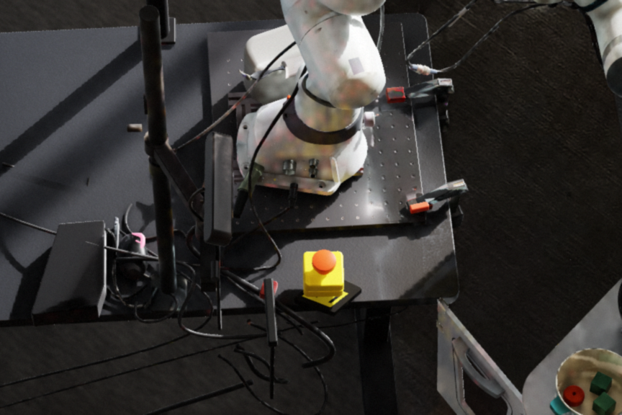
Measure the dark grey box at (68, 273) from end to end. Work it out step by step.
Real size ≈ 17.1 cm
Opposite edges: (68, 223), (68, 322)
Size in the image = 322 - 223 = 99 px
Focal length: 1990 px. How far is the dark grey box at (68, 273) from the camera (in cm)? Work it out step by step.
Distance = focal length · real size / size in the image = 1990 · 17.1 / 99 = 343.7 cm
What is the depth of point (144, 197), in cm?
343.3
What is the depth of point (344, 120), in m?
3.265
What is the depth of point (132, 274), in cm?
333.8
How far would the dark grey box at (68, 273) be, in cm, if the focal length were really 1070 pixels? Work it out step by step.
Distance = focal length · real size / size in the image = 1070 · 17.1 / 99 = 184.8 cm
